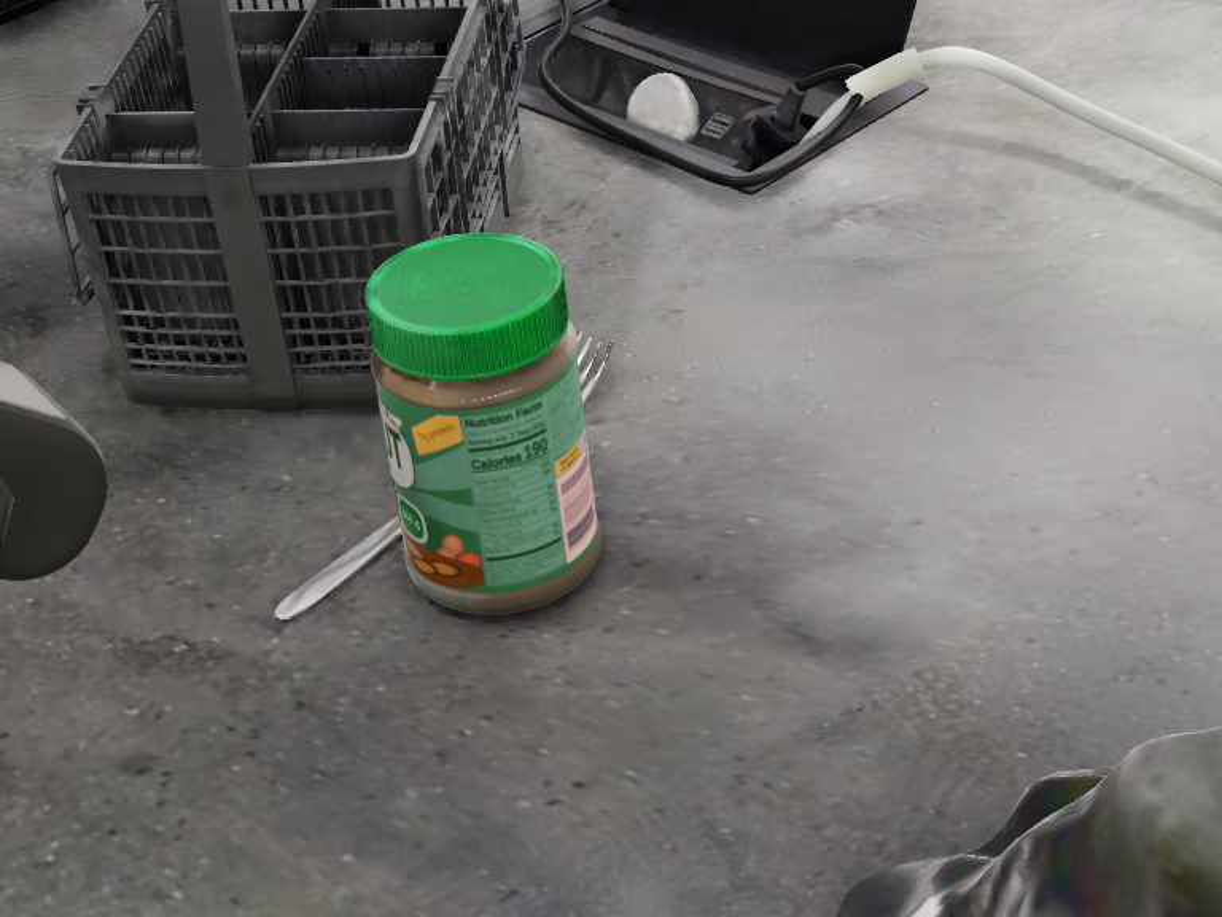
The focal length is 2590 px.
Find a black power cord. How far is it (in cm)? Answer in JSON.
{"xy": [715, 177], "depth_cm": 123.1}
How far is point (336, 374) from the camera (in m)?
1.086
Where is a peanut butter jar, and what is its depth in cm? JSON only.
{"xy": [487, 494], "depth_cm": 93.7}
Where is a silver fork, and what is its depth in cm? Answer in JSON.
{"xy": [369, 548], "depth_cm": 100.8}
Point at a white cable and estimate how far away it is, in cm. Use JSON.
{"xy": [937, 58], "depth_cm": 127.7}
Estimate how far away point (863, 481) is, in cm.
103.4
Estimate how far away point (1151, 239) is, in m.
1.178
